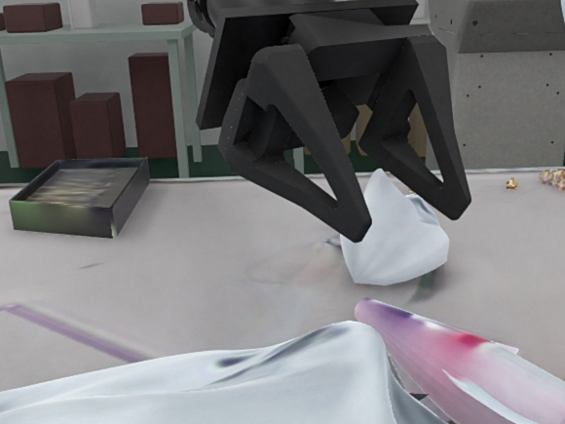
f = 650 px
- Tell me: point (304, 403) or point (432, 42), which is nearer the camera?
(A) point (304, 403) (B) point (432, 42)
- A
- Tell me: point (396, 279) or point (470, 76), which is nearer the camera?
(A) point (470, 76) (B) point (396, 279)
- B
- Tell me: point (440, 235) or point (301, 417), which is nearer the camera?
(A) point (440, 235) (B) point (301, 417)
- B
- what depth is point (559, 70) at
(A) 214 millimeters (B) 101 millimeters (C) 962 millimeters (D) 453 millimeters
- C
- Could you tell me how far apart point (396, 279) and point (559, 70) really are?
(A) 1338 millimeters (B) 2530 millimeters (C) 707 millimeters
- C
